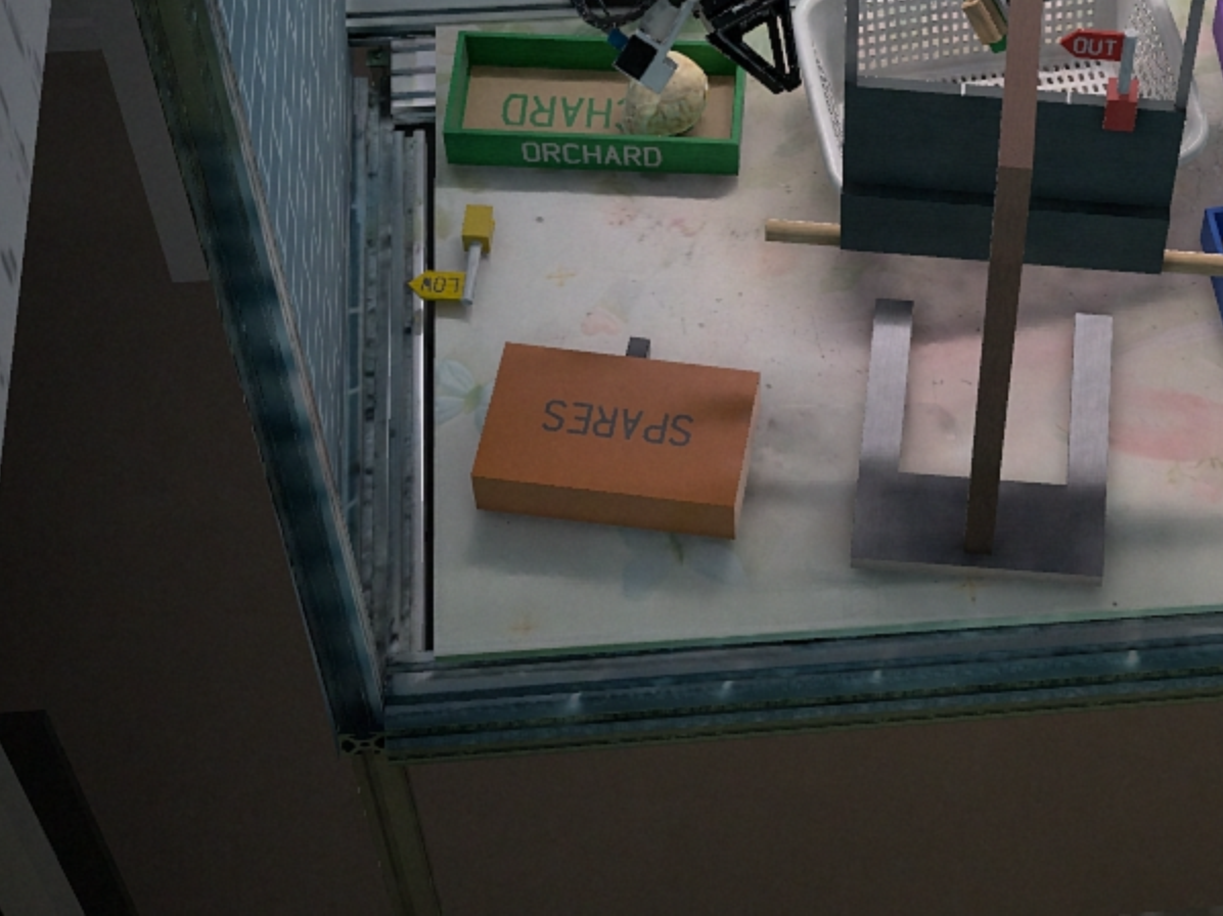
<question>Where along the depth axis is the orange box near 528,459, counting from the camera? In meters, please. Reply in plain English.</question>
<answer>The z-distance from the camera to the orange box near 528,459 is 2.33 m.</answer>
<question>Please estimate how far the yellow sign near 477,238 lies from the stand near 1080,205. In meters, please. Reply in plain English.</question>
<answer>The straight-line distance between the yellow sign near 477,238 and the stand near 1080,205 is 0.58 m.</answer>
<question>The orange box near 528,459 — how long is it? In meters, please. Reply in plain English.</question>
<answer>The longest side of the orange box near 528,459 is approximately 0.23 m.</answer>
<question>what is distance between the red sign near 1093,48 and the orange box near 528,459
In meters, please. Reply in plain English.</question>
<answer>Straight-line distance, the red sign near 1093,48 to the orange box near 528,459: 0.60 m.</answer>
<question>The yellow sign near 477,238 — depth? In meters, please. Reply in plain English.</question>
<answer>Measured from the camera, the yellow sign near 477,238 is 2.51 m away.</answer>
